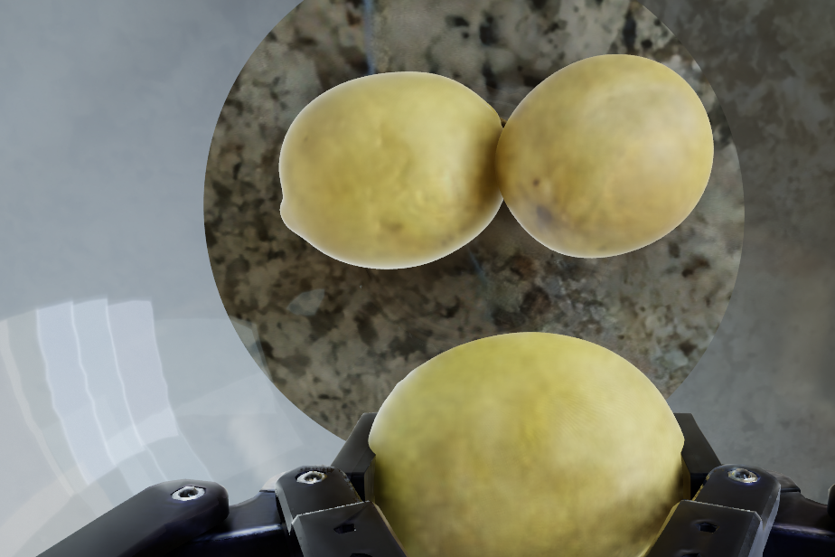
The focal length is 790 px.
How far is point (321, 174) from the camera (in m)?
0.214
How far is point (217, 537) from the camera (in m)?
0.123
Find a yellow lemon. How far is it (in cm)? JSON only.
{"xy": [360, 136], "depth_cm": 21.2}
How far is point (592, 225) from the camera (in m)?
0.212
